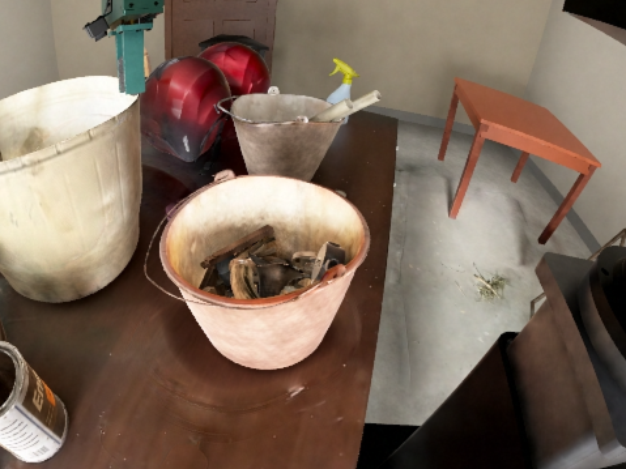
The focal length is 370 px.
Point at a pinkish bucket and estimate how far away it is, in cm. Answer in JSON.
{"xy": [252, 205], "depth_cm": 53.4}
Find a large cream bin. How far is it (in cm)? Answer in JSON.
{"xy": [77, 237], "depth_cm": 43.2}
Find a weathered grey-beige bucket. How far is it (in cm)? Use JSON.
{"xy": [264, 119], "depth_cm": 86.1}
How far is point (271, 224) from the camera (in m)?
0.56
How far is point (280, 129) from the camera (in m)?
0.69
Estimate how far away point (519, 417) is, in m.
0.22
